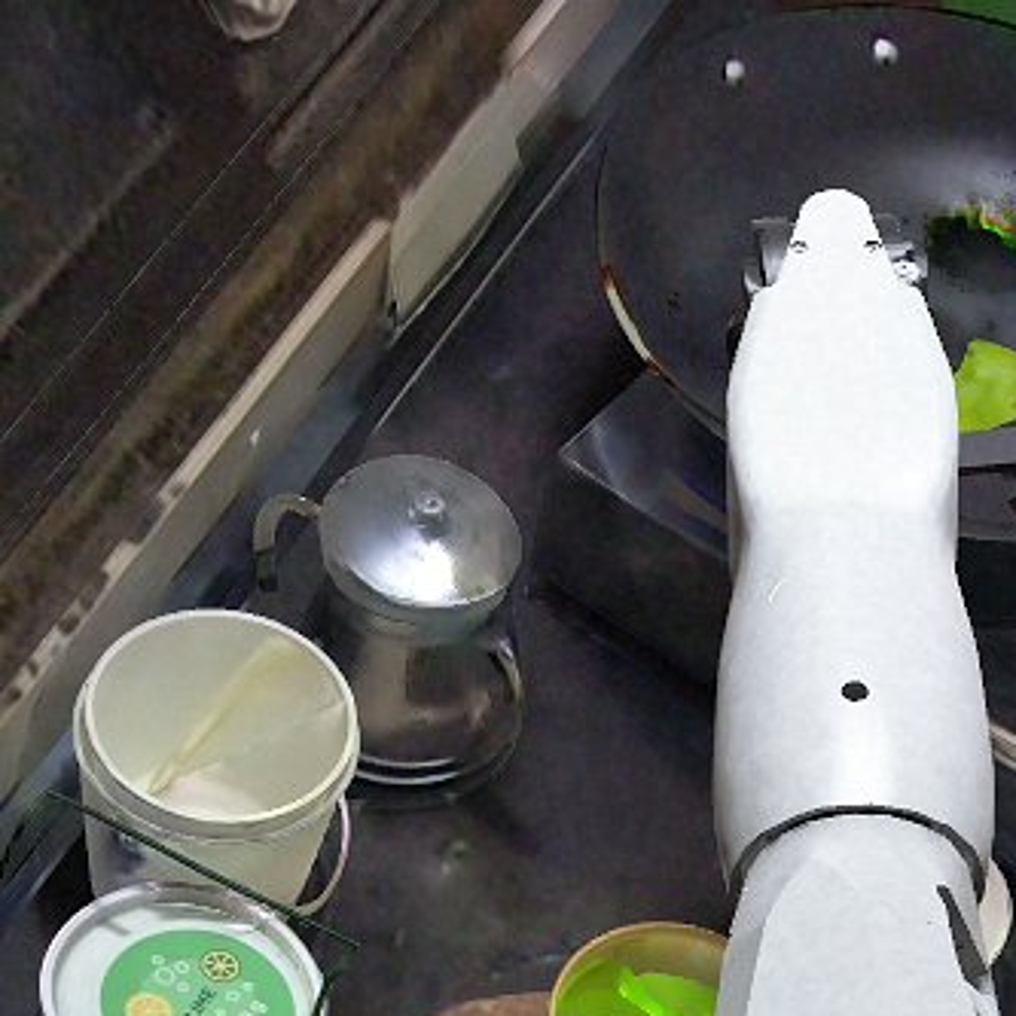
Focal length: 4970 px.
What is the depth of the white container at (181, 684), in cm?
227.4
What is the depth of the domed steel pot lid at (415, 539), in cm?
233.9
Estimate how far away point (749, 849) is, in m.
1.822
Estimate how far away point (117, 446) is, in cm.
241.1
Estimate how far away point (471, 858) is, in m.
2.426
